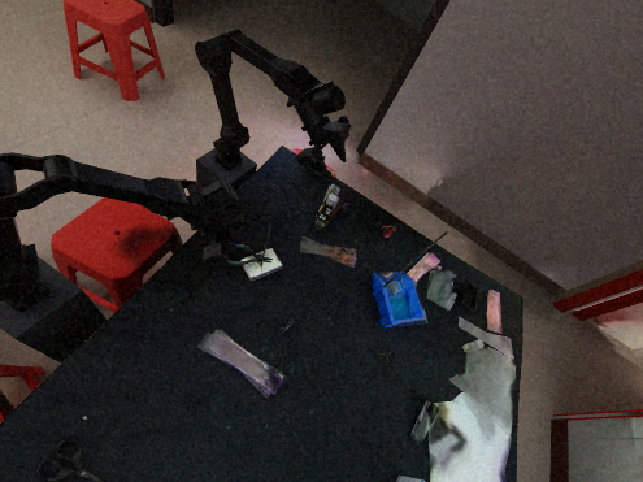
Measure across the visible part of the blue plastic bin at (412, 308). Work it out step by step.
Real size ≈ 14.4 cm
Edges: (376, 304), (419, 293)
Size in pixels = √((419 − 376)² + (304 − 293)²) = 44 px
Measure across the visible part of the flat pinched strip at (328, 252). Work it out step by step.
Real size ≈ 19.9 cm
Edges: (301, 241), (355, 263)
Size in pixels = √((355 − 301)² + (263 − 241)²) = 58 px
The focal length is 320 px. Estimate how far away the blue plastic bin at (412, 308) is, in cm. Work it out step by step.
Depth = focal length × real size / size in pixels = 320 × 14.4 / 44 = 104.7 cm
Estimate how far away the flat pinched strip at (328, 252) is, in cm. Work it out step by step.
Depth = focal length × real size / size in pixels = 320 × 19.9 / 58 = 109.8 cm
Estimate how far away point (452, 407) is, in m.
0.974
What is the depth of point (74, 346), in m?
0.896
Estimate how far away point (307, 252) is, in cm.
105.1
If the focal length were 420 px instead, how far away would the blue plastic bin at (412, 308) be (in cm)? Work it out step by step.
Depth = focal length × real size / size in pixels = 420 × 14.4 / 44 = 137.5 cm
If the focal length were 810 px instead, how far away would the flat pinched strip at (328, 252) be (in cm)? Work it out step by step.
Depth = focal length × real size / size in pixels = 810 × 19.9 / 58 = 277.9 cm
